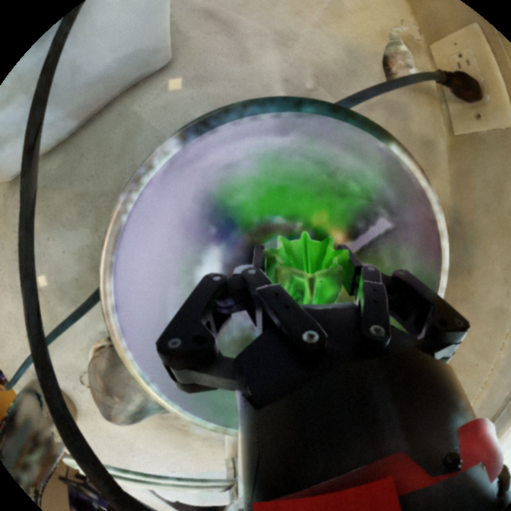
Q: After going 2.1 centimetres forward, am I still short of the power cord plug located at <447, 82>?
a: No b: Yes
A: a: No
Q: left shift needed to align gripper with the power cord plug located at <447, 82>?
a: No b: Yes
A: a: No
